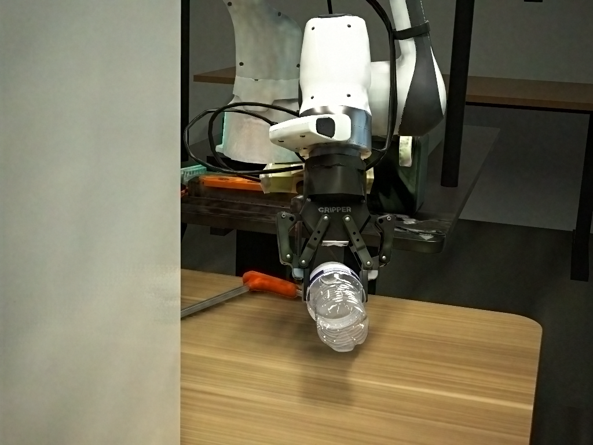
less depth (the point at column 176, row 144 vs the clear plastic water bottle at column 346, row 327) ... the point at column 176, row 144
nearest pick (the point at column 57, row 210, the large hex key at column 267, row 285) ... the point at column 57, row 210
estimated depth of the point at column 215, row 142 ... 1.956 meters
distance camera to the point at column 533, row 387 ... 0.985 meters
